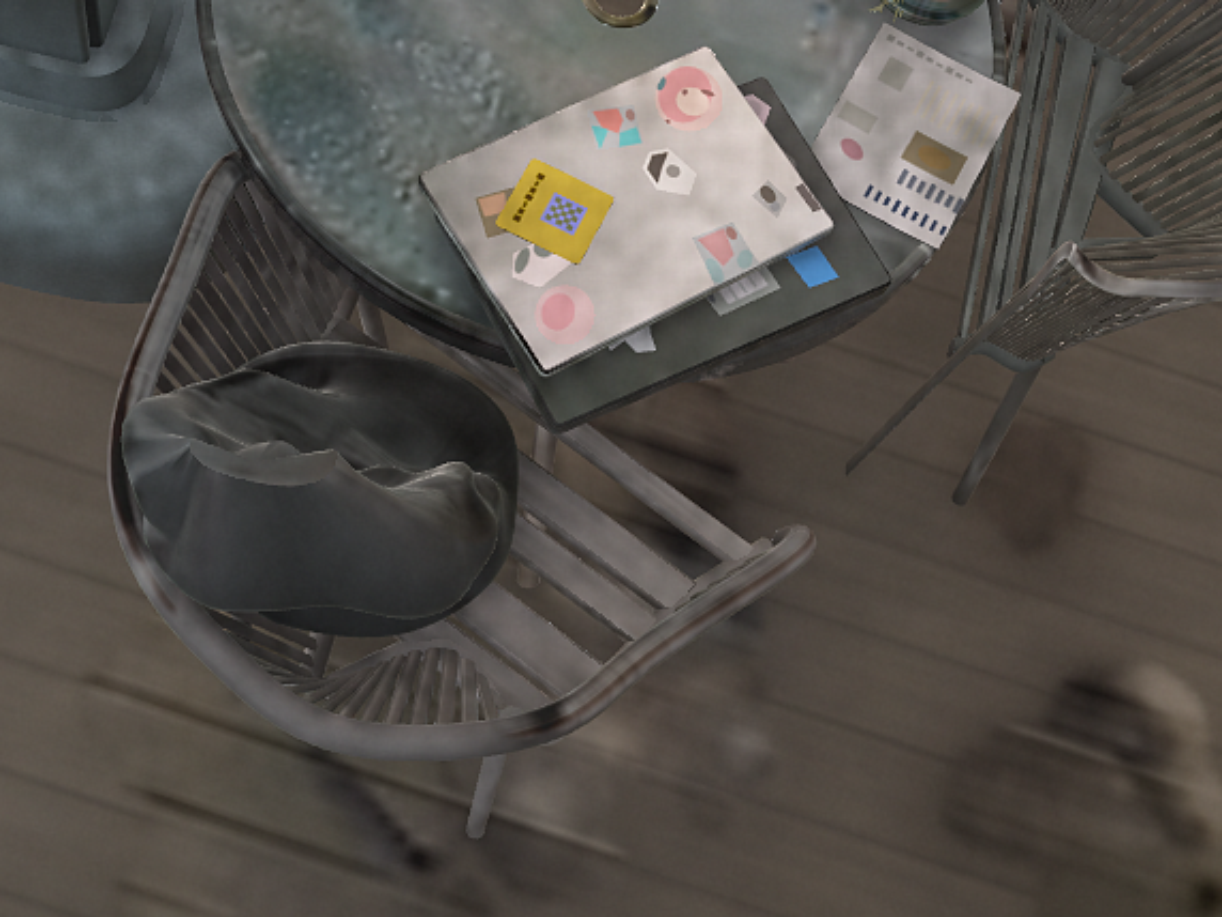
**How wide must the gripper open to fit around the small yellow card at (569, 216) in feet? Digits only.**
0.3

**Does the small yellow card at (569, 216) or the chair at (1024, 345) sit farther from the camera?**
chair

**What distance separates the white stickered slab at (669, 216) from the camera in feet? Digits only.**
4.0

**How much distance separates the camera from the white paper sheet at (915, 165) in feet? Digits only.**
4.4

